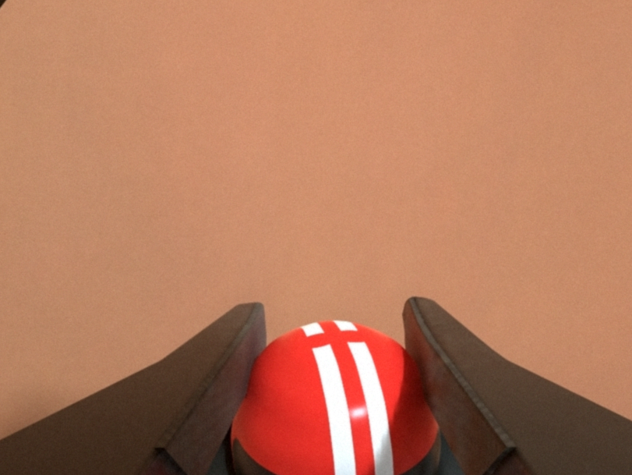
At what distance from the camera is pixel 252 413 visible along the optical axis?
0.09 meters

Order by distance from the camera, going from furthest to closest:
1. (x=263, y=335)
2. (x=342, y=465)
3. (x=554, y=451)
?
(x=263, y=335)
(x=342, y=465)
(x=554, y=451)

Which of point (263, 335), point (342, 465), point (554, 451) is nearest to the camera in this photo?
point (554, 451)

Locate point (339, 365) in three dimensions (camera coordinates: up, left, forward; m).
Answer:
(-0.018, -0.003, 0.087)

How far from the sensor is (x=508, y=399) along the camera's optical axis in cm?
6.5

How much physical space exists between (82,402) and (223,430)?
0.02m

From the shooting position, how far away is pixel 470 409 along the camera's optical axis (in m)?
0.07

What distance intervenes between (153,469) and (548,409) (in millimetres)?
39

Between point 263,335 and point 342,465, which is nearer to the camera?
point 342,465

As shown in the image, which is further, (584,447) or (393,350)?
(393,350)

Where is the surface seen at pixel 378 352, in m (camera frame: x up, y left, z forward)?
(-0.017, -0.009, 0.091)

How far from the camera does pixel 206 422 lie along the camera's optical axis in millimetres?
69

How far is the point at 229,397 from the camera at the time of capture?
0.265ft

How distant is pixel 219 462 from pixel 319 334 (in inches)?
1.02

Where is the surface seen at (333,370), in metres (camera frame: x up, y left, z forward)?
(-0.019, -0.003, 0.087)

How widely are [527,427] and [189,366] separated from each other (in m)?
0.04

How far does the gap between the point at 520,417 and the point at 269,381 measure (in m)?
0.04

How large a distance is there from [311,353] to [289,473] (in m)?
0.02

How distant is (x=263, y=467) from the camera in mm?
86

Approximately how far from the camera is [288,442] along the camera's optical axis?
84mm

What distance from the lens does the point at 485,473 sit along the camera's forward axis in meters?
0.06

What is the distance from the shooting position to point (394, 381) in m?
0.09

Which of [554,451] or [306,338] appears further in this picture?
[306,338]
